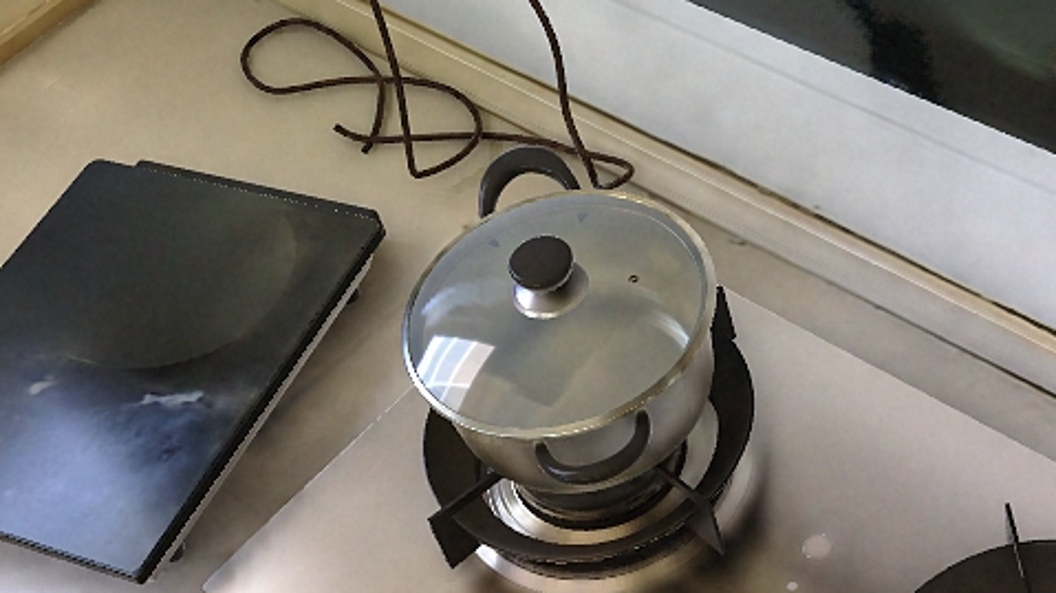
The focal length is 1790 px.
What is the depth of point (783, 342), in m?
1.369
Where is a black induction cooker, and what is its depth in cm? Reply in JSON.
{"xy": [128, 294], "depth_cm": 143.6}
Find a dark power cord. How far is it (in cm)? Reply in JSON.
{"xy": [587, 162], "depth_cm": 136.6}
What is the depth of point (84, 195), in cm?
152.0
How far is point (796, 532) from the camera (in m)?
1.258
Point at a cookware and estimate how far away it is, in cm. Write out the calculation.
Position in the image: (530, 296)
Edges: (414, 387), (703, 243)
Size in the image = √((703 - 414)² + (387 - 243)²) = 323 px
Actual size ≈ 21.4 cm
Distance from the camera = focal length · actual size / size in the image = 1790 · 21.4 / 323 = 118.6 cm
